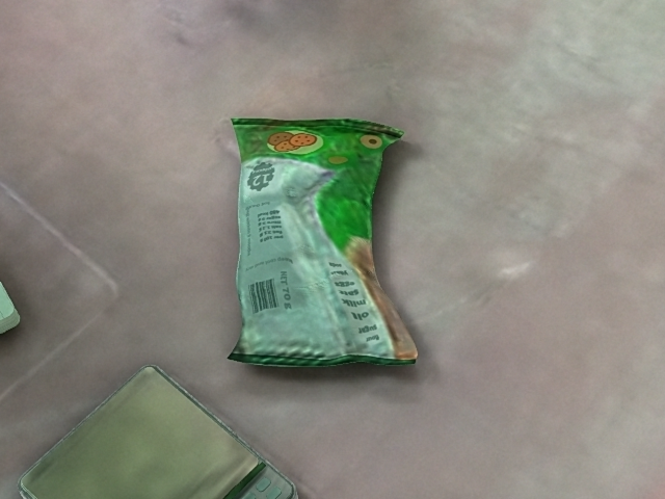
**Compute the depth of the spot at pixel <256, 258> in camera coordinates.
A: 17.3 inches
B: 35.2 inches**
B

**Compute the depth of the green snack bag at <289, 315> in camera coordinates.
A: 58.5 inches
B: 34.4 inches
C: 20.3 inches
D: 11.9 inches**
B

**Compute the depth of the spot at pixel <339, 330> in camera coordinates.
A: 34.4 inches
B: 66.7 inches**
A

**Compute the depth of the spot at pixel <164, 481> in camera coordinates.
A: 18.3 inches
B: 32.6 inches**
B

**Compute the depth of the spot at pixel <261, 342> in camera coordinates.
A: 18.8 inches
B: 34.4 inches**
B

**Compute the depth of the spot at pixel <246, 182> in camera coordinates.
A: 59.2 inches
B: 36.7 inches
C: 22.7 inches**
B

